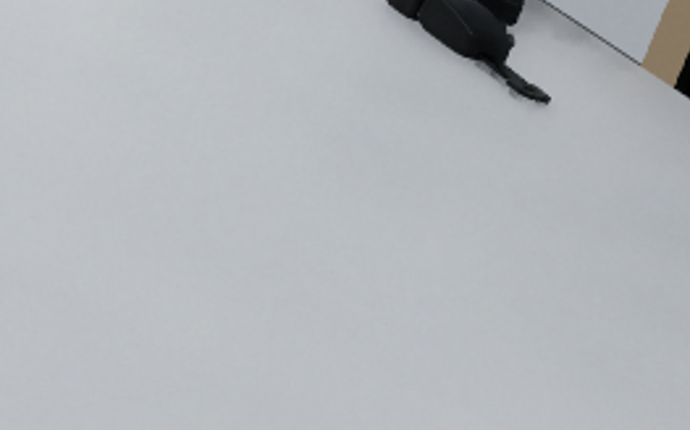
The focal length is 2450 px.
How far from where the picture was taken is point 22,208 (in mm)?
1203

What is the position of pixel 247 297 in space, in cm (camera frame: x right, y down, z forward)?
(-4.7, 4.0, 120.4)

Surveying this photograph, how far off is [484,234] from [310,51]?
323 millimetres

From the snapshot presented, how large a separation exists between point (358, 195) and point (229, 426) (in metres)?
0.414

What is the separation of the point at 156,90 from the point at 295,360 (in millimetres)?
385

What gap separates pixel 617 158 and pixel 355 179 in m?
0.365

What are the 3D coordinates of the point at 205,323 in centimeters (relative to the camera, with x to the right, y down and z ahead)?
(-6.5, 5.1, 114.8)

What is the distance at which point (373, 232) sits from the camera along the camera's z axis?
1.385 m

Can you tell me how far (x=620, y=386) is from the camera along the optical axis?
50.74 inches

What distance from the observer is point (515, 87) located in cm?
184.7

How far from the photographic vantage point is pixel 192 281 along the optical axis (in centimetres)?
119.6

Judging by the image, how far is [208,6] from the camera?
5.745 ft

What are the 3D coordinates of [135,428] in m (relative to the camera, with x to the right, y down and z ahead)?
(-0.085, 0.087, 1.005)

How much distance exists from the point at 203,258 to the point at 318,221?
5.64 inches

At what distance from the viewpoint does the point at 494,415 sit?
117.7 centimetres

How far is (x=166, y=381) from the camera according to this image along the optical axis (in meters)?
1.064

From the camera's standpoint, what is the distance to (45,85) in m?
1.416
